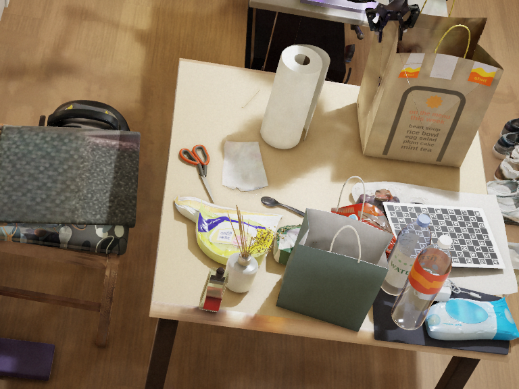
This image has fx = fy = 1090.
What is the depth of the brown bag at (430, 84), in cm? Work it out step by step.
Real size: about 41.3 cm
Endpoints: (411, 161), (447, 16)
Size in the image = sqrt((447 - 411)^2 + (161 - 16)^2) = 149 px
Depth = focal length * real size / size in the image = 1090 * 41.3 / 149 = 302.1 cm
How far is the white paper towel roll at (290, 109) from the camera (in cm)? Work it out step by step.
Real size: about 29.9 cm
Endpoints: (279, 148), (309, 44)
Size in the image = sqrt((309 - 279)^2 + (148 - 44)^2) = 108 px
Depth = focal length * real size / size in the image = 1090 * 29.9 / 108 = 301.8 cm
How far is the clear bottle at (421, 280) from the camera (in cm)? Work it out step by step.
Real size: about 8.1 cm
Endpoints: (408, 274), (440, 289)
Size in the image = sqrt((440 - 408)^2 + (289 - 274)^2) = 35 px
Depth = focal length * real size / size in the image = 1090 * 8.1 / 35 = 252.3 cm
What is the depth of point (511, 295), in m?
3.82
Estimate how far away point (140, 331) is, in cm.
342.7
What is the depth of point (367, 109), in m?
3.06
